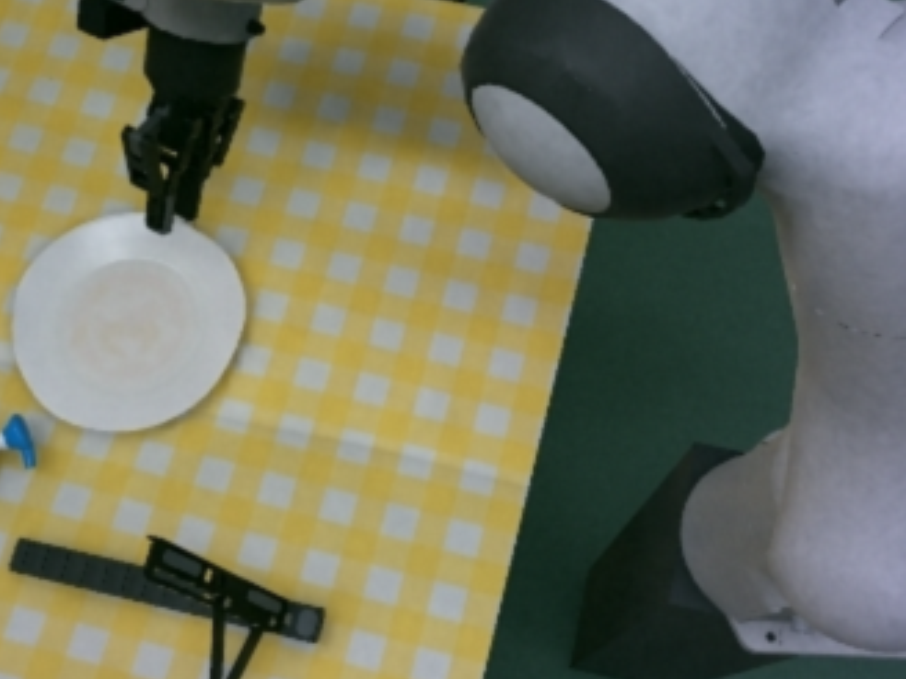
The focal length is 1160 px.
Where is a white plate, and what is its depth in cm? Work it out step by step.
Position in the image: (158, 316)
Opposite edges: (13, 321), (243, 321)
Size in pixels = 243 - 13 = 230 px
Physical size: about 20.4 cm
Depth = focal length * physical size / size in pixels = 1160 * 20.4 / 230 = 102.9 cm
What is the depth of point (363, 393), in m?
1.01
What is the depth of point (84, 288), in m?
1.05
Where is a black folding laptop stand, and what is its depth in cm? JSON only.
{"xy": [167, 567], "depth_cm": 76.5}
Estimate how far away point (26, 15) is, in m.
1.15
